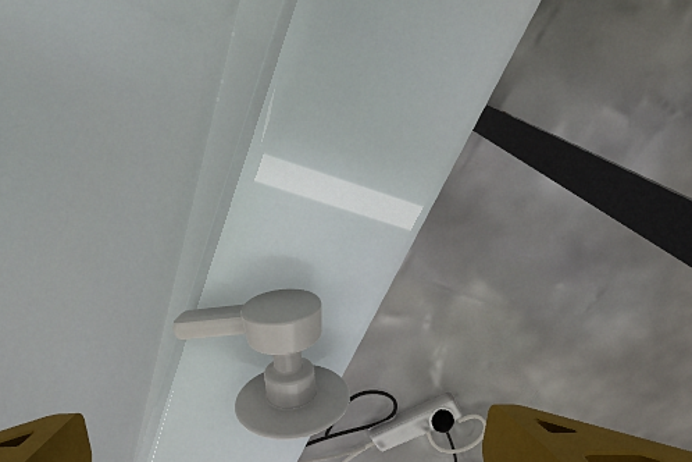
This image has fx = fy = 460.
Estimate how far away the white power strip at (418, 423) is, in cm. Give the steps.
Actual size: about 20.4 cm
Endpoints: (373, 443), (459, 406)
Size in pixels = sqrt((459 - 373)^2 + (443 - 406)^2) = 94 px
Distance = focal length * actual size / size in pixels = 460 * 20.4 / 94 = 99.8 cm
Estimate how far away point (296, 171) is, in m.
0.150
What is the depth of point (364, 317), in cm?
17.9
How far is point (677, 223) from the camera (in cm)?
36.3
